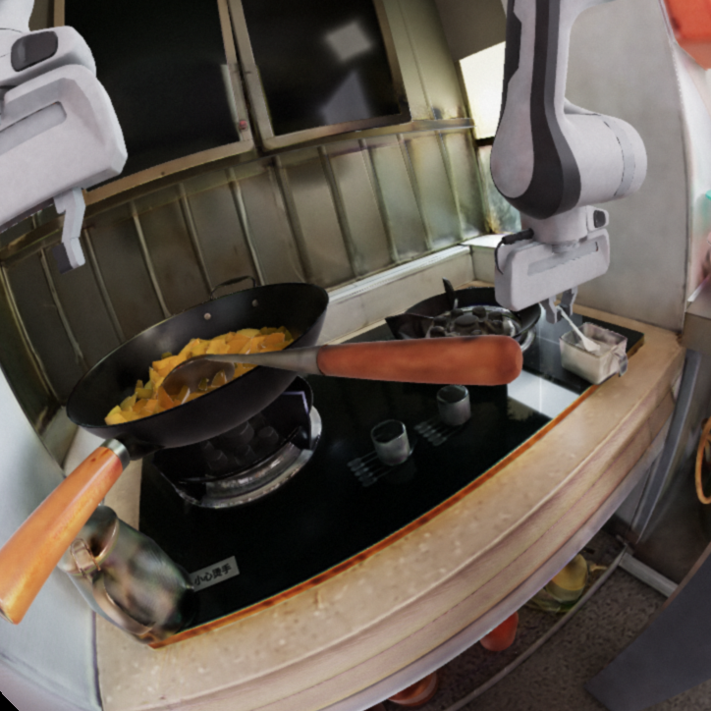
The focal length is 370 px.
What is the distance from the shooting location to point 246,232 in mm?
679

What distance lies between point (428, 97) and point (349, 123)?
0.283 metres

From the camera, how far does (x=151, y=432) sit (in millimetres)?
279

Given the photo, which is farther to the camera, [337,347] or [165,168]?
[165,168]

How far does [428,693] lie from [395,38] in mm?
1451

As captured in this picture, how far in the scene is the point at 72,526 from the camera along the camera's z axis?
16.7 centimetres

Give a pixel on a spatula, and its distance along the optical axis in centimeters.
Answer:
(407, 357), 17.7 centimeters

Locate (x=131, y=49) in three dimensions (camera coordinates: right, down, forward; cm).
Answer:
(-43.5, -53.8, 42.2)

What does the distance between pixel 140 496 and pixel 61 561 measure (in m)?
0.244

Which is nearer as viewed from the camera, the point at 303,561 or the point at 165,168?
the point at 303,561

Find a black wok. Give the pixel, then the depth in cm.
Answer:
[256,389], 31.2 cm

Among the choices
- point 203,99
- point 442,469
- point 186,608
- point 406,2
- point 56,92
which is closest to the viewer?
point 56,92

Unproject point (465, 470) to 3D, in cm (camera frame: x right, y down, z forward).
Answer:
(11.1, 12.0, 35.5)

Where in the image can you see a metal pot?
(94,564)

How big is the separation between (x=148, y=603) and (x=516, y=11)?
1.919ft

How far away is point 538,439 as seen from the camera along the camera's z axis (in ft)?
1.224

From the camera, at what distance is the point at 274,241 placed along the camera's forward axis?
711mm

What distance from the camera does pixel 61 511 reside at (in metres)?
0.165

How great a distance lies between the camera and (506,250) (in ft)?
1.276

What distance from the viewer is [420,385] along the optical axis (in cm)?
51.7
